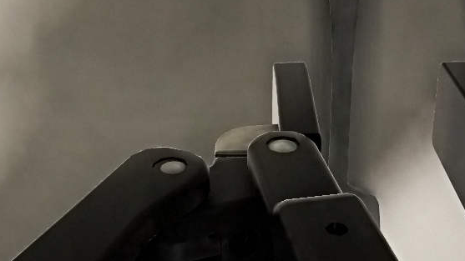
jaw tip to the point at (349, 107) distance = 23 mm.
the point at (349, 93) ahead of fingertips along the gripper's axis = 20 mm.
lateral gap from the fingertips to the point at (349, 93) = Left 1 mm.
